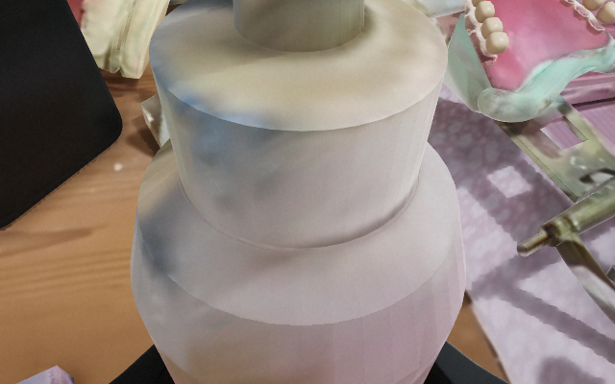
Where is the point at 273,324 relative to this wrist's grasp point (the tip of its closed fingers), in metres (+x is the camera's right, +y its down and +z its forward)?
(-0.001, -0.020, -0.069)

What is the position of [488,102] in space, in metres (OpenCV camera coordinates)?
(0.065, -0.032, 0.170)

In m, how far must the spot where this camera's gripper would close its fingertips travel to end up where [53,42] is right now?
0.153

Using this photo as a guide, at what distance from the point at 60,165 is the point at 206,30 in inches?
7.46

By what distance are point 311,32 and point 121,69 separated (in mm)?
224

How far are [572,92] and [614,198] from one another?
0.103 metres

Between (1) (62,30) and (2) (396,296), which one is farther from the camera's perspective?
(1) (62,30)

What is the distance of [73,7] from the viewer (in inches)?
8.42

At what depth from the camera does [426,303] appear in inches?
2.03

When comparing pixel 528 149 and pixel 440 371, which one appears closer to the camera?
pixel 440 371

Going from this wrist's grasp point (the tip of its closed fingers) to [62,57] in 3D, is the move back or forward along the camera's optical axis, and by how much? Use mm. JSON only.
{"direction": "forward", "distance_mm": 77}

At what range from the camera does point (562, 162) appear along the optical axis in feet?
0.592

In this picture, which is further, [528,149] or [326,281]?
[528,149]

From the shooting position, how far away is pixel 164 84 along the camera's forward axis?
0.039 meters

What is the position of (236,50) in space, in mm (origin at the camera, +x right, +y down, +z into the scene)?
(-6, -12, 40)

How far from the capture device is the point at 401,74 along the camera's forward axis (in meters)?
0.039

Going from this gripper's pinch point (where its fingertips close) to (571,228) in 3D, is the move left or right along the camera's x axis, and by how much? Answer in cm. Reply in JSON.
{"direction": "right", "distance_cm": 8.8}

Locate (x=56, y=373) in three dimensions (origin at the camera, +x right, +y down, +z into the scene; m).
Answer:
(-0.075, 0.054, 0.140)

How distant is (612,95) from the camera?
25.4 centimetres

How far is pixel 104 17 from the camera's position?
21.4cm

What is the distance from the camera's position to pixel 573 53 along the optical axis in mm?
184

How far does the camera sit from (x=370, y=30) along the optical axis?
42 millimetres

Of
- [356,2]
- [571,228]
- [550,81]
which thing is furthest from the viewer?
[550,81]

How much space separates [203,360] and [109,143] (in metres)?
0.195

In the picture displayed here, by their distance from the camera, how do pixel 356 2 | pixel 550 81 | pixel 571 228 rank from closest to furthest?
pixel 356 2 → pixel 571 228 → pixel 550 81

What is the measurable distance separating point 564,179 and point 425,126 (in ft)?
0.518
